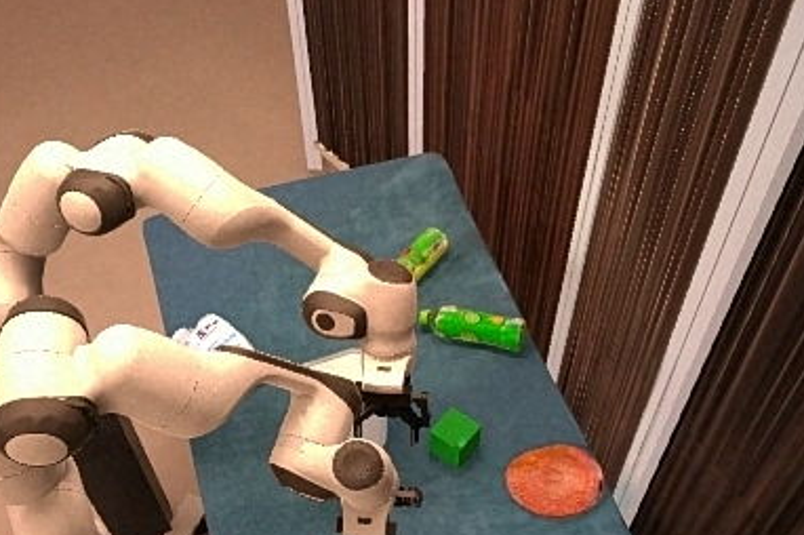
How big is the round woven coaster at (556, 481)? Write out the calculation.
Actual span ≈ 17.9 cm
Edge pixels: (507, 482), (604, 482)
Apparent span = 604 - 507 = 97 px
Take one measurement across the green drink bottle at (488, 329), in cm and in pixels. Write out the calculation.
Actual span ≈ 20.2 cm
Edge pixels: (427, 318), (523, 336)
Apparent span = √((523 - 427)² + (336 - 318)²) = 98 px
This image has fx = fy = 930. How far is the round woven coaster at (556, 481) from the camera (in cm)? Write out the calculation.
Depth = focal length × actual span / apparent span = 930 × 17.9 / 97 = 171.6 cm
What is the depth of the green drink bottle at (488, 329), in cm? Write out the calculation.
Depth = focal length × actual span / apparent span = 930 × 20.2 / 98 = 191.7 cm
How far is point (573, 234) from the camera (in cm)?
209.2
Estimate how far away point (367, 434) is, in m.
1.728
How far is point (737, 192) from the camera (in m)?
1.183
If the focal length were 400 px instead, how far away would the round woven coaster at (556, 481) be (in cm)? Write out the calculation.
Depth = focal length × actual span / apparent span = 400 × 17.9 / 97 = 73.8 cm
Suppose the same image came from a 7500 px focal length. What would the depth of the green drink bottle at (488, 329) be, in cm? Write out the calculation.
Depth = focal length × actual span / apparent span = 7500 × 20.2 / 98 = 1545.9 cm
